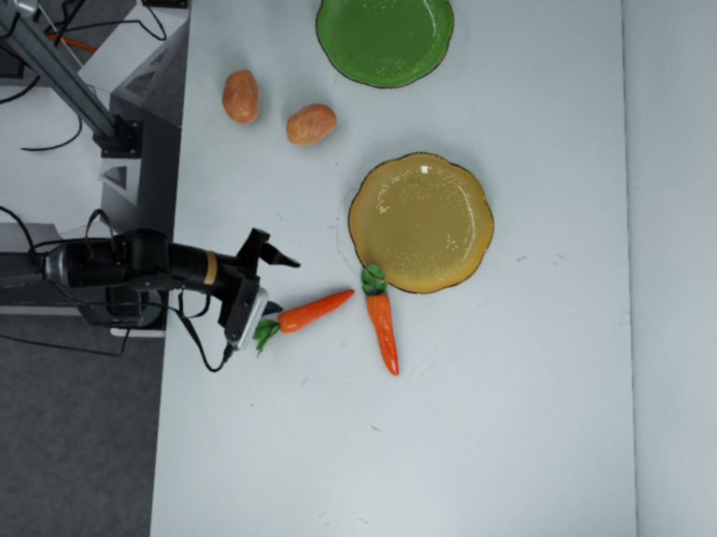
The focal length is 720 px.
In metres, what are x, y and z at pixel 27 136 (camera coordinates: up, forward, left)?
(0.253, 1.377, 0.634)

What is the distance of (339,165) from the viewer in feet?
4.200

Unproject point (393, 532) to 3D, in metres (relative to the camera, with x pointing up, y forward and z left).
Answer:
(-0.434, 1.179, -0.057)

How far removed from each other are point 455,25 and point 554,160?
0.312 meters

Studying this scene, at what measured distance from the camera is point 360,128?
1.293m

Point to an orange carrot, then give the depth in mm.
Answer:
[372,287], 1224 mm

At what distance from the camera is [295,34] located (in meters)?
1.319

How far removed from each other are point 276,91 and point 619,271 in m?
0.689

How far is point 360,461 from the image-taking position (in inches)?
47.11

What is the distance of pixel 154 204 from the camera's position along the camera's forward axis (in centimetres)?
154.7

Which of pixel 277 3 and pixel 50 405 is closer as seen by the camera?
pixel 277 3

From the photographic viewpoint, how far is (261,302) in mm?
921

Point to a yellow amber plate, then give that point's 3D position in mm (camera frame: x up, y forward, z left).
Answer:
[447, 221], at (83, 1264, -157)

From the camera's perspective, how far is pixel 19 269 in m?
0.842

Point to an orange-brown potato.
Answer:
[312, 129]

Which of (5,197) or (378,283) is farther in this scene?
(5,197)

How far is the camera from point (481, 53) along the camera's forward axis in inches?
52.07

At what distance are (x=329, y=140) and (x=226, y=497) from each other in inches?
25.11

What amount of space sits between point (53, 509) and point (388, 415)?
1152 millimetres

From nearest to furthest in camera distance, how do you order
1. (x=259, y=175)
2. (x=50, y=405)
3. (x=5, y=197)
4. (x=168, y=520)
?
(x=168, y=520) < (x=259, y=175) < (x=5, y=197) < (x=50, y=405)
